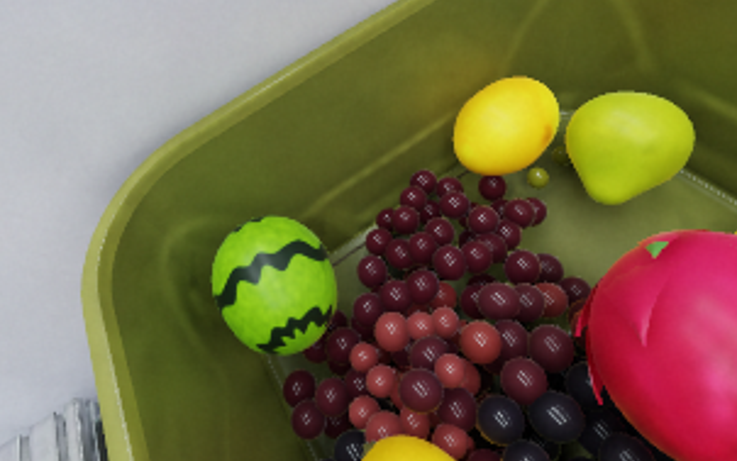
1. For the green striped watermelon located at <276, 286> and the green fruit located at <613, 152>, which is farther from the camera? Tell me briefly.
Farther: the green fruit
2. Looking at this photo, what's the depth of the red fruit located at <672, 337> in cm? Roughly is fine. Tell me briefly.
16 centimeters or so.
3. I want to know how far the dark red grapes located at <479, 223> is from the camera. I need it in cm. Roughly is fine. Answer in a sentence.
It's roughly 30 centimeters from the lens.
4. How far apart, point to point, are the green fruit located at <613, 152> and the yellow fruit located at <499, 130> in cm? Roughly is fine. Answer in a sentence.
It's about 7 centimeters.
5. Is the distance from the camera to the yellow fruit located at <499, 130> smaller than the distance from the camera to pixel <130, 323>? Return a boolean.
False
